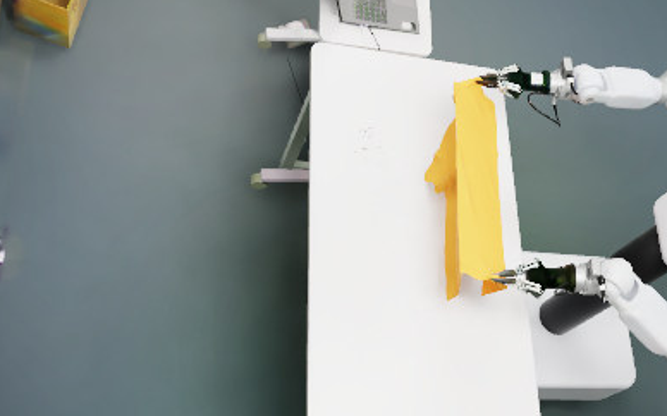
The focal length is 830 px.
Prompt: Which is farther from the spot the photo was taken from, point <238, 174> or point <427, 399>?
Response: point <238, 174>

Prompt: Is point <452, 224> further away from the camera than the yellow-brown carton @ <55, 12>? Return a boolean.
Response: false

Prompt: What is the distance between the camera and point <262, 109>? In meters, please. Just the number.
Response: 3.16

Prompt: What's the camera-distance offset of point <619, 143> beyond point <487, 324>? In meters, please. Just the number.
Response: 1.35

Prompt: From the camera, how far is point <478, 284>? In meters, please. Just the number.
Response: 2.20

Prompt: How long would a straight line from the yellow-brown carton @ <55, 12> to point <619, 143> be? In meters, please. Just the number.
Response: 2.30

